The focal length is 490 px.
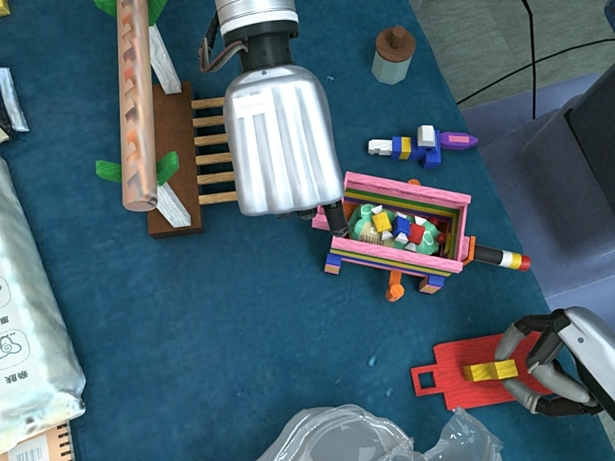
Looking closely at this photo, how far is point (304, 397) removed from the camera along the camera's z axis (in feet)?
1.80

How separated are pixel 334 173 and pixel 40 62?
1.728ft

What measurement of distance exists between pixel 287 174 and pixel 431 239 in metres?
0.24

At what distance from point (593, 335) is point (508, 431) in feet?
0.65

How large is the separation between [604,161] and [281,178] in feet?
1.46

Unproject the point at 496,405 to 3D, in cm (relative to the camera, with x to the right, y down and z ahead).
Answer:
(20.9, 19.4, 54.7)

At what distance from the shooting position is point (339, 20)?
0.69 meters

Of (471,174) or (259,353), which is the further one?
(471,174)

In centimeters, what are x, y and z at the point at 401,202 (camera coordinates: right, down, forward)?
(10.2, -3.0, 53.3)

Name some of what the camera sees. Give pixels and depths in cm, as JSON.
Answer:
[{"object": "jar", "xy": [391, 74], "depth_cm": 64.2}, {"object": "brown wooden lid", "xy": [394, 50], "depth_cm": 61.7}, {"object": "yellow sweet", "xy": [384, 221], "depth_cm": 51.5}, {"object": "tan rod", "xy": [146, 185], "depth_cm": 41.4}]

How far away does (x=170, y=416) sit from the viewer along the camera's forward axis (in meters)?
0.54

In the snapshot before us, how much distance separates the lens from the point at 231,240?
0.60 meters

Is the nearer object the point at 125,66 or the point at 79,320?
the point at 125,66

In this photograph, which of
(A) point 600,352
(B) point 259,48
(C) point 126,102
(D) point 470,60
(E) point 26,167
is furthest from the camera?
(D) point 470,60

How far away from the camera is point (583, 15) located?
1.59 m

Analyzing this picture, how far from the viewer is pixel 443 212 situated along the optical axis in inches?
21.03

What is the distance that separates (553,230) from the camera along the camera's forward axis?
2.533 feet

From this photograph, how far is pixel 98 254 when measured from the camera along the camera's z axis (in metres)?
0.59
